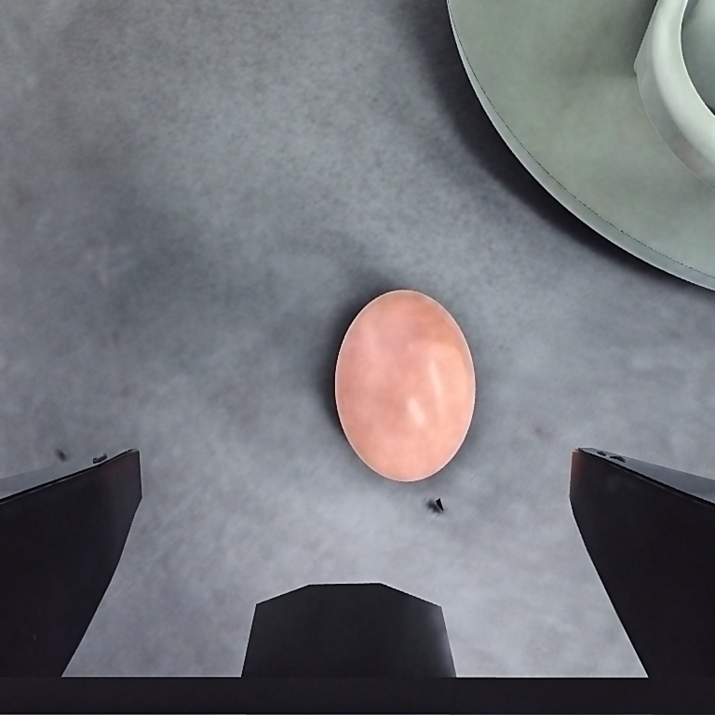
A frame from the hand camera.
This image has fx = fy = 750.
pre-approach fingertip alignment for pixel [597, 181] = Right: 6.9 cm / up: 5.3 cm.
gripper tip distance to the brown egg = 7.8 cm.
pixel [21, 418] left or right of hand = Left.
end-effector offset to pixel [537, 303] = Right: 6.2 cm / up: 1.3 cm / forward: 13.3 cm.
